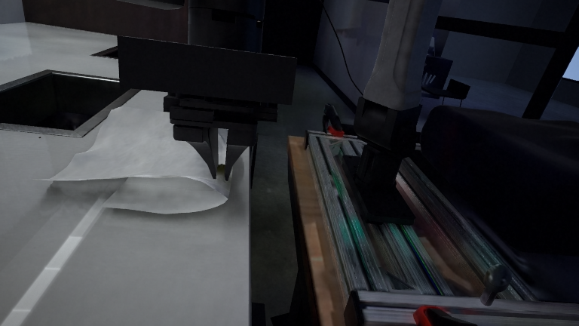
### between the spot at (383,259) and the spot at (119,88) which is further from camera
the spot at (119,88)

### between the spot at (228,136) and the spot at (415,152) which is further from camera
the spot at (415,152)

### between the spot at (249,260) and the spot at (96,118) which is further from camera
the spot at (96,118)

### Give me the range from the camera to the spot at (420,32). Give it in cm.
around 38.6 cm

### For the log: distance between the spot at (415,152) and the spot at (96,118), in cm?
around 62.3 cm

